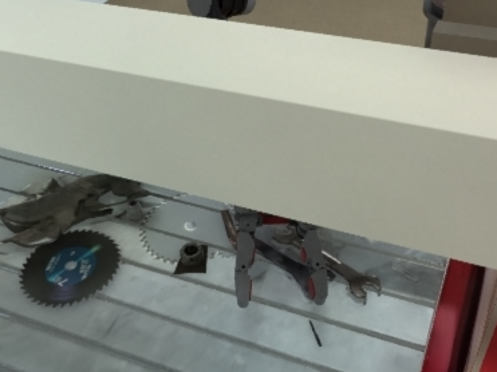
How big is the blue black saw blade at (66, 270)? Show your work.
Actual size ≈ 18.8 cm
Opposite edges: (24, 294), (116, 243)
Apparent size = √((116 - 24)² + (294 - 243)²) = 105 px
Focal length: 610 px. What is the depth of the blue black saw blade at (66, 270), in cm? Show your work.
Depth = focal length · actual size / apparent size = 610 · 18.8 / 105 = 109.2 cm
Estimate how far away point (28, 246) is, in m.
1.188
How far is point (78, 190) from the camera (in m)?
1.231
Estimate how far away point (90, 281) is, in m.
1.112
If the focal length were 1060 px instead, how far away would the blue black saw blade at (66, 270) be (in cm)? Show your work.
Depth = focal length · actual size / apparent size = 1060 · 18.8 / 105 = 189.8 cm
